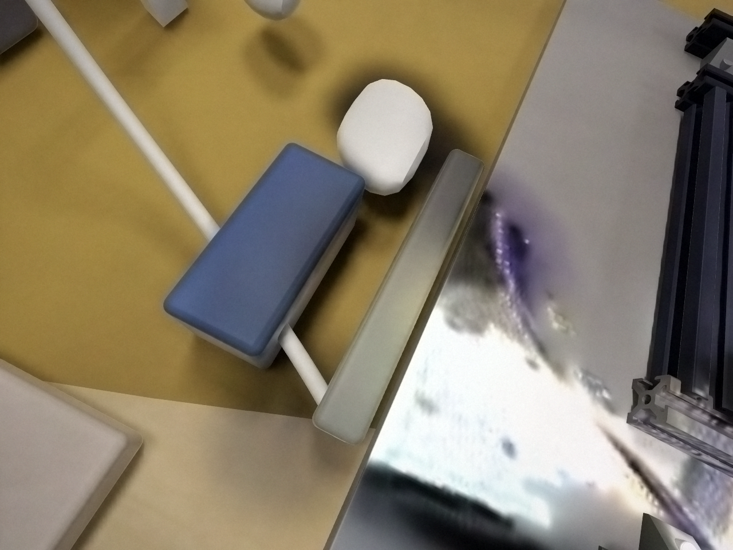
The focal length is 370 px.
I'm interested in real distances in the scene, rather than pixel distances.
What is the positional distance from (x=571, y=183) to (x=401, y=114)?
11.7 cm

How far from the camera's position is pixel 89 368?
0.514ft

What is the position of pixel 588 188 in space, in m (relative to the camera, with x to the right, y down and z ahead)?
(0.133, -0.052, 0.220)

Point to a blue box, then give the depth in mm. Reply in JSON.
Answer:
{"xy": [274, 242], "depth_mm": 142}

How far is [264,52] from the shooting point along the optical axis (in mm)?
239

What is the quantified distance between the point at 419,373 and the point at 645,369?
0.12m

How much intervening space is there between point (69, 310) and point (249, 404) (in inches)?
3.59

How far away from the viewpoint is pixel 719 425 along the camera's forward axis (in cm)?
16.2

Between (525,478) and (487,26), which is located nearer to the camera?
(525,478)

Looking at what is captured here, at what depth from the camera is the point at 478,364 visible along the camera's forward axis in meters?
0.17

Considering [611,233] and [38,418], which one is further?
[611,233]

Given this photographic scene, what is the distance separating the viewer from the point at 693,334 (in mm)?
165

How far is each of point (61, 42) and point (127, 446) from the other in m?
0.15

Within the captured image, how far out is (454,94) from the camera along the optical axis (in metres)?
0.25

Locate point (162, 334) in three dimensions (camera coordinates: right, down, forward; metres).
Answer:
(-0.092, 0.027, 0.166)

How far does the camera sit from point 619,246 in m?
0.21

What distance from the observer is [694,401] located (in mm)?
157

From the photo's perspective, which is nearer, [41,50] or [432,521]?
[432,521]
